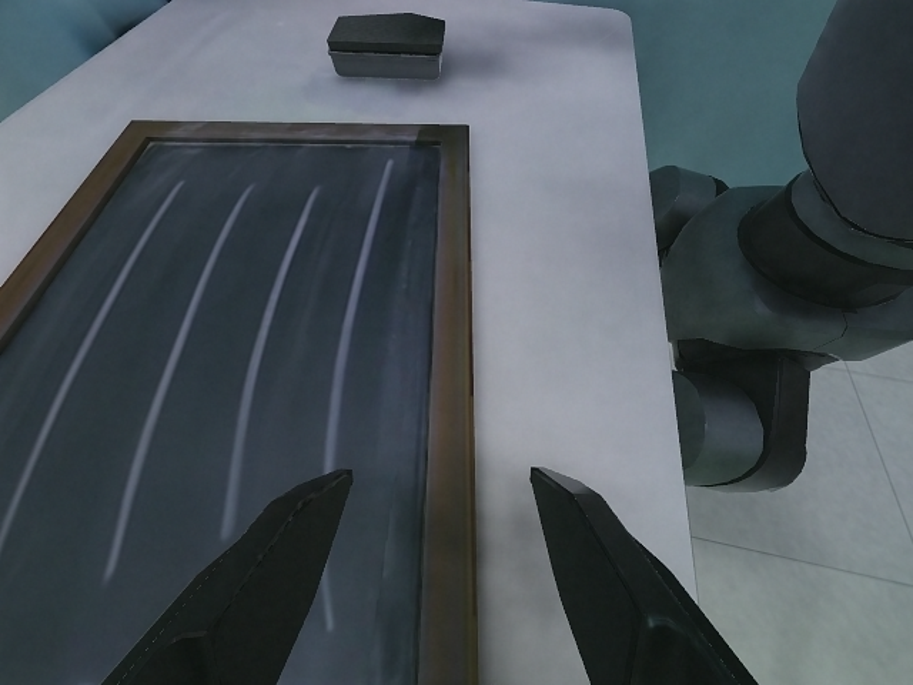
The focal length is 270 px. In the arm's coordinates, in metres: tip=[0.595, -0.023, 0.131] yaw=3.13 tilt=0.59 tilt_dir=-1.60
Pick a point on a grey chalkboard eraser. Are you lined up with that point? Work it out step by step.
Grey chalkboard eraser: pixel (381, 36)
Going straight down, the gripper lands at: (447, 469)
Offset right in the image: about -0.064 m
Offset up in the image: about 0.373 m
Image right, in the arm's axes = (cos(yaw), sin(yaw)) = (cos(3.13), sin(3.13)) = (-1.000, 0.012)
Image up, in the arm's axes = (-sin(yaw), cos(yaw)) = (-0.012, -1.000)
Move = offset right * image right + offset up * image up = -0.064 * (-1.000, 0.012) + 0.373 * (-0.012, -1.000) = (0.060, -0.374) m
Goal = tip + move = (0.595, -0.023) + (0.060, -0.374) = (0.655, -0.397) m
Distance to move = sqrt(0.060^2 + (-0.374)^2) = 0.379 m
Lined up (within 0.02 m)? 0.379 >= 0.02, so no
